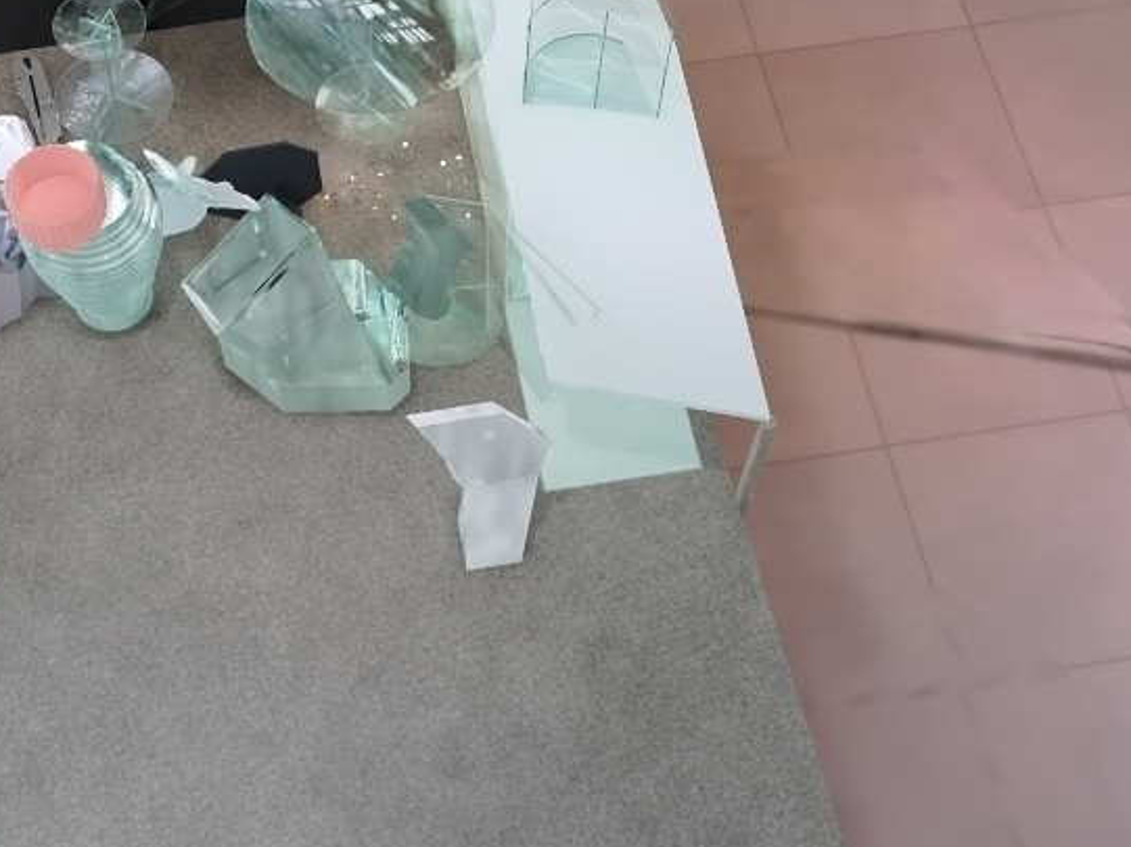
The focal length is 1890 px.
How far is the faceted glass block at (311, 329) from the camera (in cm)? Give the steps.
Real size ≈ 27.3 cm
Endpoints: (218, 244), (393, 405)
Size in pixels = √((393 − 218)² + (405 − 244)²) = 238 px
Distance = focal length × real size / size in pixels = 1890 × 27.3 / 238 = 216.8 cm
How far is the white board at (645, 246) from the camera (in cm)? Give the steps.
Real size ≈ 22.5 cm
Endpoints: (524, 277), (721, 227)
Size in pixels = √((721 − 524)² + (277 − 227)²) = 203 px
Distance = focal length × real size / size in pixels = 1890 × 22.5 / 203 = 209.5 cm
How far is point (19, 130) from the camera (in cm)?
236.0
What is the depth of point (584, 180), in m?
2.09
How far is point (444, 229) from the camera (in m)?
1.98
